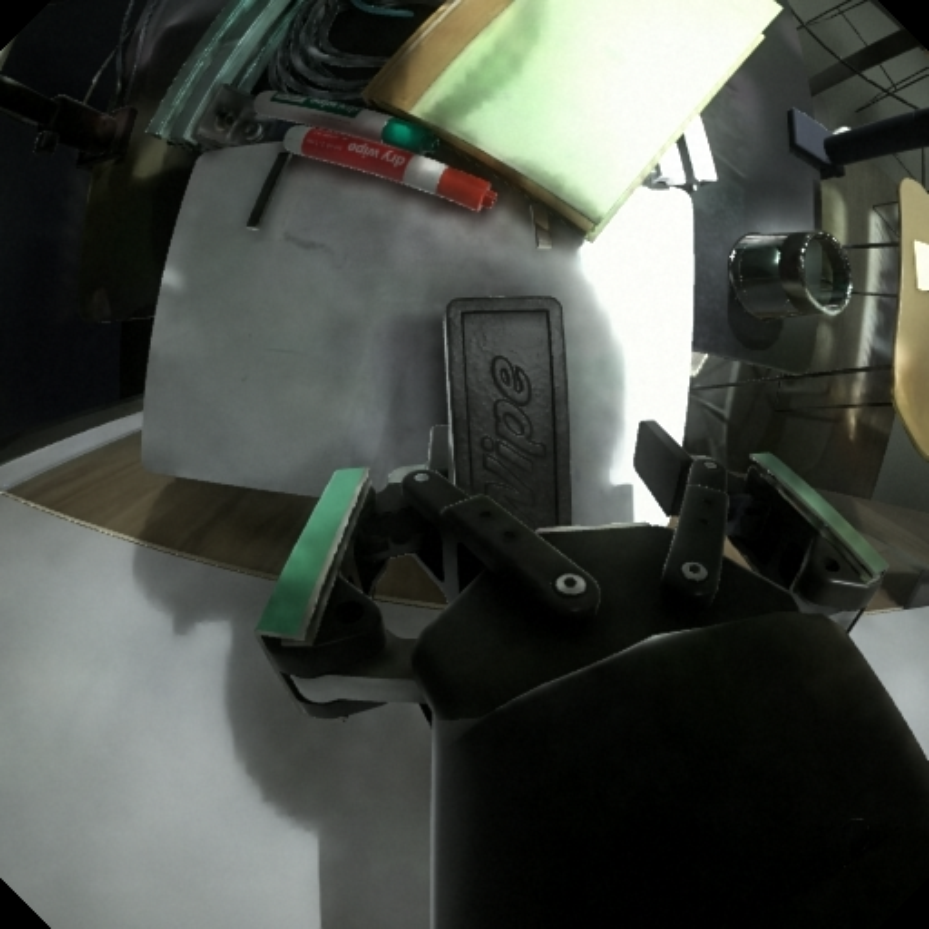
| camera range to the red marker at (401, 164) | 17.1cm |
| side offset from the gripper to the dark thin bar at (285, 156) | left: 13.0cm |
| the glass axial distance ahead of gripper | 6.4cm |
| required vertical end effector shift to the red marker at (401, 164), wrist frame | up: 11.7cm |
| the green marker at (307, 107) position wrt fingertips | left: 11.7cm, up: 16.2cm, forward: 8.5cm |
